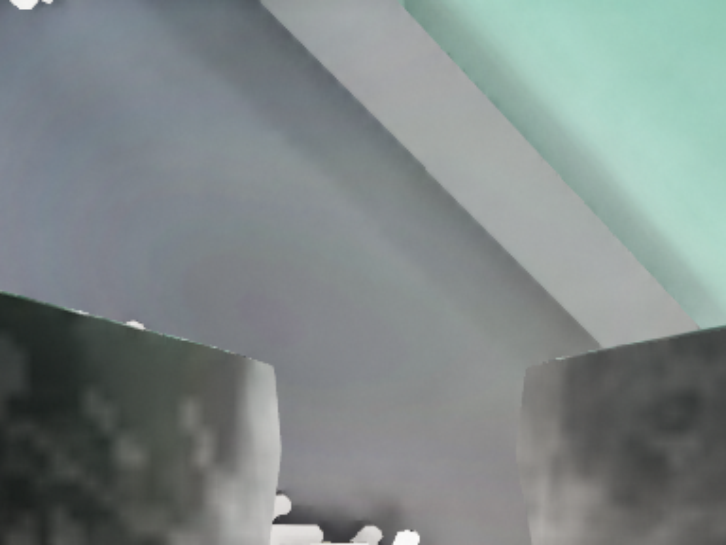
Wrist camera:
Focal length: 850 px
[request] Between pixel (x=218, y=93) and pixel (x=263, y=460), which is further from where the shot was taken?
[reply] Pixel (x=218, y=93)
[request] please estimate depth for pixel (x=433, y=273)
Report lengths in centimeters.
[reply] 13.0 cm
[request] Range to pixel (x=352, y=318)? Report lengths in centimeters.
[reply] 13.2 cm
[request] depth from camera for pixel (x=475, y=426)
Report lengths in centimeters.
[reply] 14.0 cm
